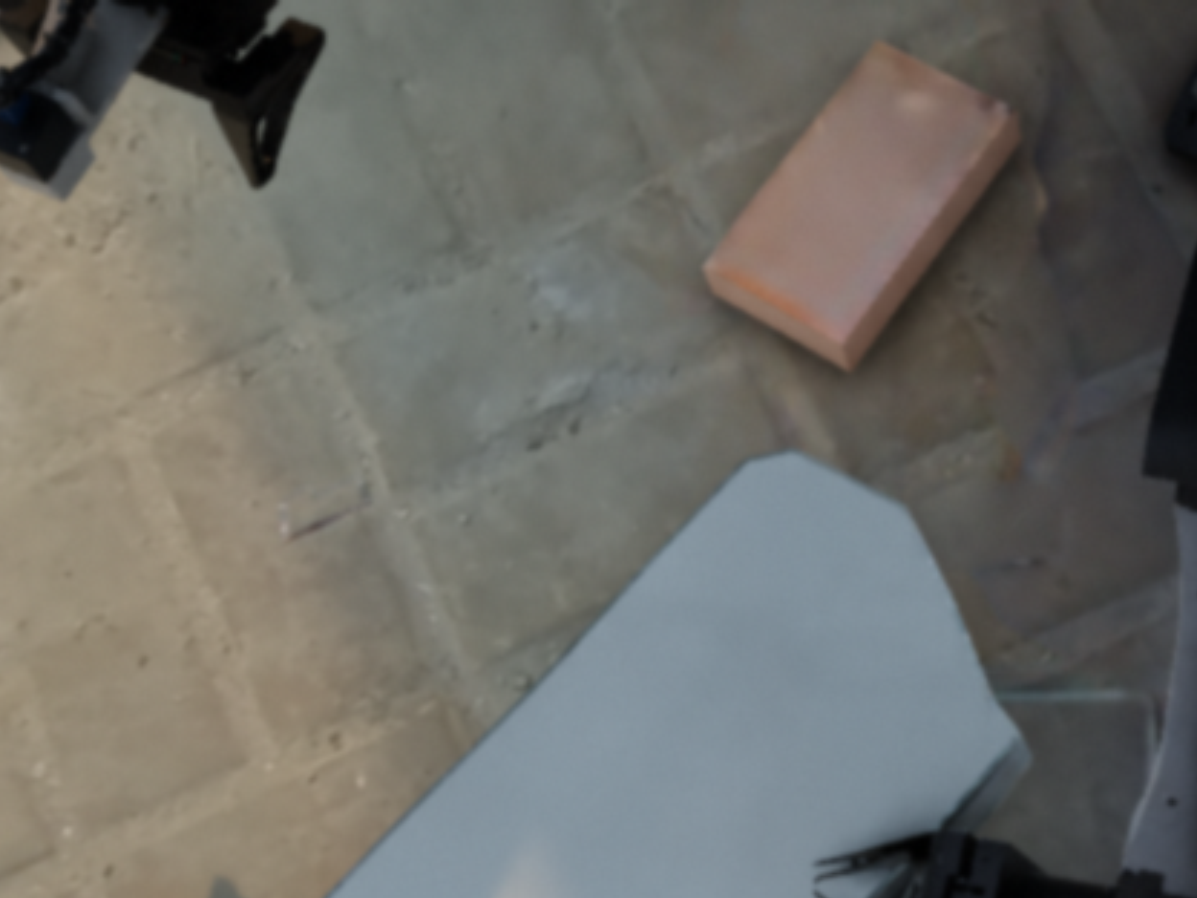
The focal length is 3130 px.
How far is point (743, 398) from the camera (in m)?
1.583
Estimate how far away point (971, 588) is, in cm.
152.4
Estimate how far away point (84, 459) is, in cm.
166.5
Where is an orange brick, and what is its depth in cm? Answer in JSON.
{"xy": [850, 197], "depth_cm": 154.3}
